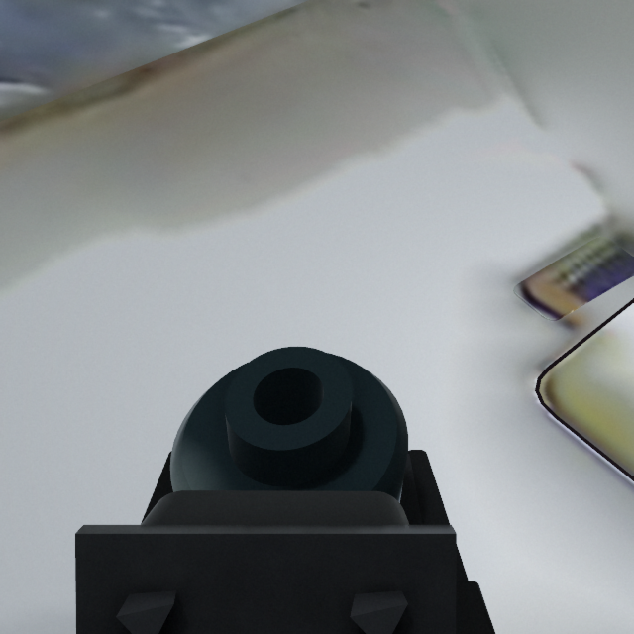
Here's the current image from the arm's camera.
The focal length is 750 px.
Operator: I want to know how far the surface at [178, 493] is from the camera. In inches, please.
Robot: 2.7 inches
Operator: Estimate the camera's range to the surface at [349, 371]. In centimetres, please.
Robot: 12.2 centimetres
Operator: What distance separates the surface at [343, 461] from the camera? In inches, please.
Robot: 4.4 inches
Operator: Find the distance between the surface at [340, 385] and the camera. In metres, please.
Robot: 0.109 metres
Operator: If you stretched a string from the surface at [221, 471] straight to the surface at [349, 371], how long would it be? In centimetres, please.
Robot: 2.6 centimetres
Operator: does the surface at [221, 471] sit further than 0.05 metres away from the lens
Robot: Yes
